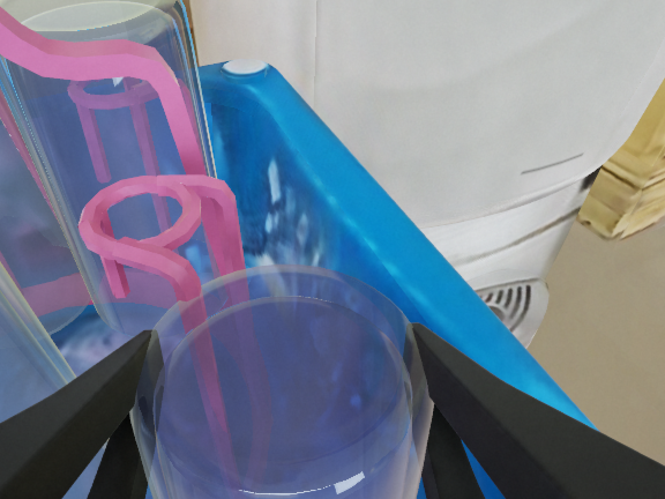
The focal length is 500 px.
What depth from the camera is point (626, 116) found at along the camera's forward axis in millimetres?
373

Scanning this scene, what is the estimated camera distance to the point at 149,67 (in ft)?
0.423

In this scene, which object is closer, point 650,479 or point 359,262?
point 650,479

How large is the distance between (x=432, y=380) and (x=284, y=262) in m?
0.169

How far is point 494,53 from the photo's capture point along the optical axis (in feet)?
0.909

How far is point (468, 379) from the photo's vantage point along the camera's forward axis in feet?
0.272

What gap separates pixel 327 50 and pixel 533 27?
0.358 feet

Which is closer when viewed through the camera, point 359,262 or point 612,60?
point 359,262

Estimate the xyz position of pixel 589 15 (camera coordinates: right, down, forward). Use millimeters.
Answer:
(137, -125, 278)

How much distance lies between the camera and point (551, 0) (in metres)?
0.264

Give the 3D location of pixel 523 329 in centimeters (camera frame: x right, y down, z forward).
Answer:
(21.7, 9.2, 59.1)

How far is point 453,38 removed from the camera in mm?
268

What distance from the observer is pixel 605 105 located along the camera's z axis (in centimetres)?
33.9

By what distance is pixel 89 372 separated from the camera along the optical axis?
85 millimetres

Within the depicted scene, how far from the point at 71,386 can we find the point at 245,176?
204 mm

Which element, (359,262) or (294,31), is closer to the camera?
(359,262)

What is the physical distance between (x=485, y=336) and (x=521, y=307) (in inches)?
19.42

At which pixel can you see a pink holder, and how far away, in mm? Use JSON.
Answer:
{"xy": [126, 251], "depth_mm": 109}
